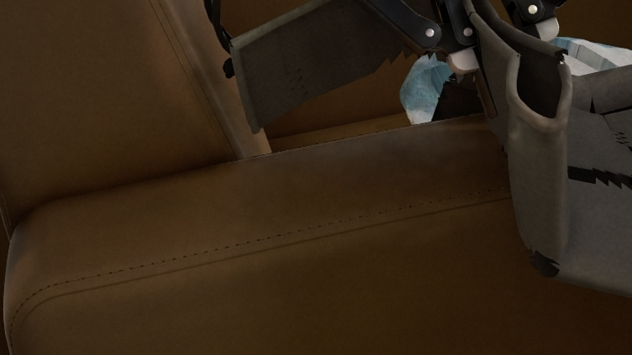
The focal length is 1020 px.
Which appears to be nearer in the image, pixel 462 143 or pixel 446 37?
pixel 446 37

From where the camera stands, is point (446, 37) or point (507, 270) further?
point (507, 270)

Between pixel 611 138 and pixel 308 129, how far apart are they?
27.54 inches

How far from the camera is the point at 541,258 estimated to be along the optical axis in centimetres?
49.9

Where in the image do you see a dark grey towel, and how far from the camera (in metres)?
(602, 250), 0.485 metres

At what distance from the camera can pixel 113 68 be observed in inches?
22.64

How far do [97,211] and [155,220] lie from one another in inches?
1.54

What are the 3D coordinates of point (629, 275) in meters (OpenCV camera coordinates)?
(0.148, 0.046, 0.484)

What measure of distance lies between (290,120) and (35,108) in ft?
2.220

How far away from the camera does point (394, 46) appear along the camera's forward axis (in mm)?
623

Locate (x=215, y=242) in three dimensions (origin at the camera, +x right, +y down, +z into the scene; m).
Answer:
(-0.053, 0.035, 0.540)

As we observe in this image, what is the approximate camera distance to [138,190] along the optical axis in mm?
598

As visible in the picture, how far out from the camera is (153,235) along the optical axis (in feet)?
1.806

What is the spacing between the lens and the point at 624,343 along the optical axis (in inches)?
24.13

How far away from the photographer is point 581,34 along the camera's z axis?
1271 millimetres

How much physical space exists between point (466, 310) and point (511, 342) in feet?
0.128

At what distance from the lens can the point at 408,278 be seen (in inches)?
22.09
